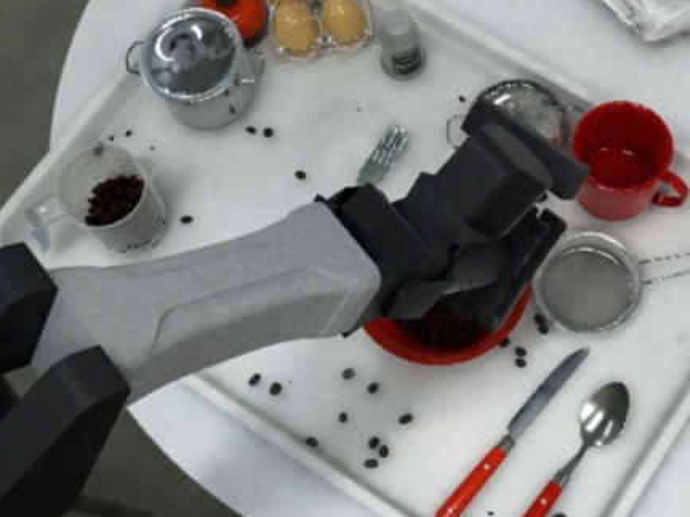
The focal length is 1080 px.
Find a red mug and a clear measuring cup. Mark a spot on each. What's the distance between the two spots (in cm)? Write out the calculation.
Red mug: at (642, 138), depth ≈ 101.6 cm
Clear measuring cup: at (80, 202), depth ≈ 101.8 cm
Difference in the image plane ≈ 53.0 cm
Depth difference = 101.8 − 101.6 = 0.2 cm
Straight-line distance = √(difference in the image plane² + depth difference²) = √(53.0² + 0.2²) = 53.0 cm
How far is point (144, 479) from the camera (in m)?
1.720
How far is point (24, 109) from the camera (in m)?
1.908
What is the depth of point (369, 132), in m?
1.069
